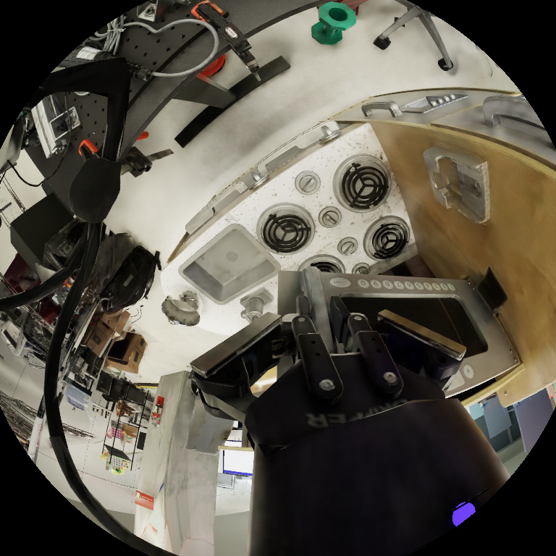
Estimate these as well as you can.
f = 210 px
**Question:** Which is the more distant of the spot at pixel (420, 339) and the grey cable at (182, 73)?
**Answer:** My answer is the grey cable at (182, 73).

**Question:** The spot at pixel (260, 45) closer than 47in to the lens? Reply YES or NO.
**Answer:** YES

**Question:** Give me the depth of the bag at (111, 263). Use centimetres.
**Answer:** That's 86.5cm.

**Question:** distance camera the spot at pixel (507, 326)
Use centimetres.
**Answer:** Depth: 15.2cm.

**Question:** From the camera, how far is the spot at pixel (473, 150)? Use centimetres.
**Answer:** I'd say 10.9cm.

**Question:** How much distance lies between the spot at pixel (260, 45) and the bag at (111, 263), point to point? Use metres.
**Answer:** roughly 1.257m

